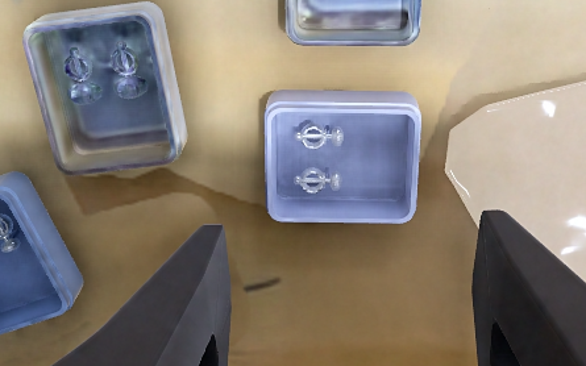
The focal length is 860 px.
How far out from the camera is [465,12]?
13.8 centimetres

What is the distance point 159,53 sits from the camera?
5.29 inches

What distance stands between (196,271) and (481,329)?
0.038 metres

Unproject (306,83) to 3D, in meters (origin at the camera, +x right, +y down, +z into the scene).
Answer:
(0.002, -0.016, 0.143)

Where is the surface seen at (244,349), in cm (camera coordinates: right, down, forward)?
(-0.9, 3.2, 16.3)

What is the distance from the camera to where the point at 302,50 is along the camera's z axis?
141 mm

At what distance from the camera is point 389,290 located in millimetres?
157

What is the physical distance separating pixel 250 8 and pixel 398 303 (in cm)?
6.0

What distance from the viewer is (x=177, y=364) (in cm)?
8.5

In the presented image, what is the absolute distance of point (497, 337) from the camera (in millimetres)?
103

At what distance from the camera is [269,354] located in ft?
0.537

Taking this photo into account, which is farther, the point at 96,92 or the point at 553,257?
the point at 96,92

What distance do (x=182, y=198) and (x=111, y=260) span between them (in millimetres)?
18

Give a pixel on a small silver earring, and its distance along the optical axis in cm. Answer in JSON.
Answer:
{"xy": [302, 136], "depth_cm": 14.0}

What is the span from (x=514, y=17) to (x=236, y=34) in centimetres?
4.5

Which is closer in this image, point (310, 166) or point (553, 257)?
point (553, 257)

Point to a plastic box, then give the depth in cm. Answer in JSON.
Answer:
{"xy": [373, 137], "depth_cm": 14.4}

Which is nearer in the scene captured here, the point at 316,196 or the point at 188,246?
the point at 188,246

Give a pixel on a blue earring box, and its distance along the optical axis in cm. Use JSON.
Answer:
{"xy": [7, 232], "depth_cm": 14.8}

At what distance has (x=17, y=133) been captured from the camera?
0.489 feet
